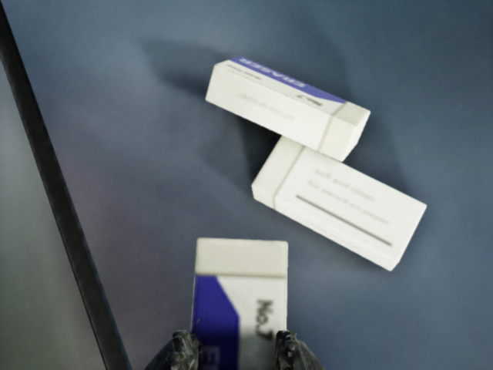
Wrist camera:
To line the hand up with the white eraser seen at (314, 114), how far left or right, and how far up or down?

right: 1.8 cm / up: 2.7 cm

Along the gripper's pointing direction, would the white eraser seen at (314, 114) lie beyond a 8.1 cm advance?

no

